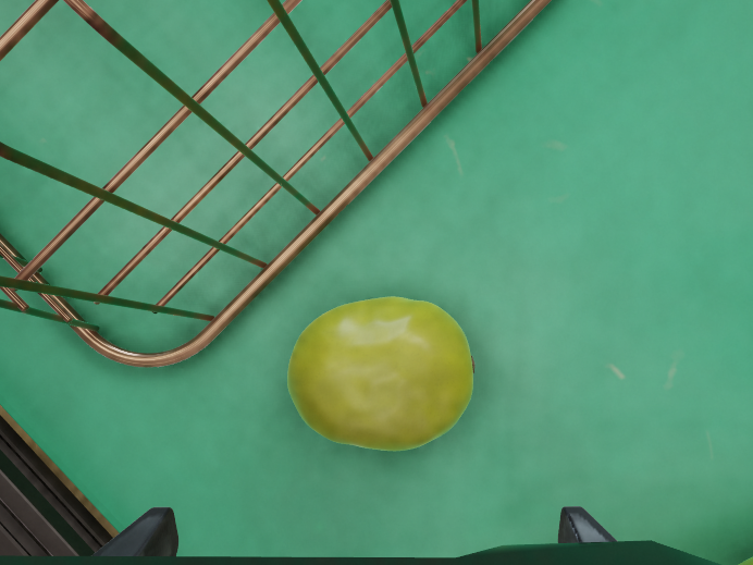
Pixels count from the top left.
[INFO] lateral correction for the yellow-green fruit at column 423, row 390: right
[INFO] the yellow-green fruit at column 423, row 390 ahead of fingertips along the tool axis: 4.9 cm
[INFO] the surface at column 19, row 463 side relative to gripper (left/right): left
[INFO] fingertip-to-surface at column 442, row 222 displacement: right: 2.0 cm, up: 3.3 cm, forward: 10.7 cm
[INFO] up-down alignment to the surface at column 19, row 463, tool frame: down: 4.4 cm
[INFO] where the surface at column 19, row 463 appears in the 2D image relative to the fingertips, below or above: above
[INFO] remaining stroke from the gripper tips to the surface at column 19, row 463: 8.0 cm
